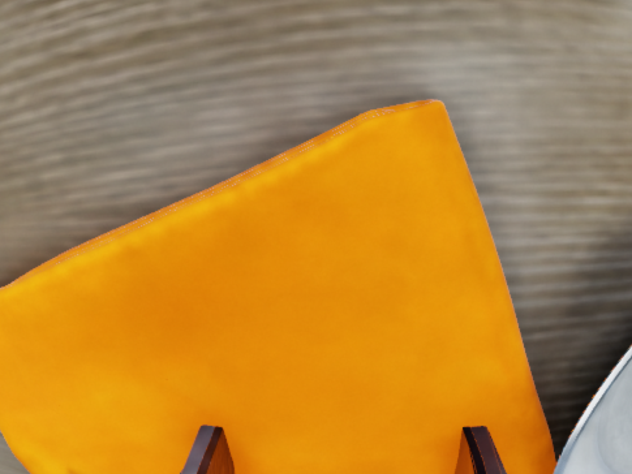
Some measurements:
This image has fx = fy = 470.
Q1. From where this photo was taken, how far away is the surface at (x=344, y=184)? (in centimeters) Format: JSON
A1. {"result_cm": 8.3}

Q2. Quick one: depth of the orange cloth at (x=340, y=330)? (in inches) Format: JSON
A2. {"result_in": 3.7}

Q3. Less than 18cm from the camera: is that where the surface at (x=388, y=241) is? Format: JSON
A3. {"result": true}

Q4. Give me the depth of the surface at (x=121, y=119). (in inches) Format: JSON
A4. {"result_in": 4.0}

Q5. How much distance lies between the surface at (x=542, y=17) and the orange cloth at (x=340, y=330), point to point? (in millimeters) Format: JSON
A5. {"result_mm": 80}

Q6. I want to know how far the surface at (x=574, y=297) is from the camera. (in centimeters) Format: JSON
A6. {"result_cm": 10.5}

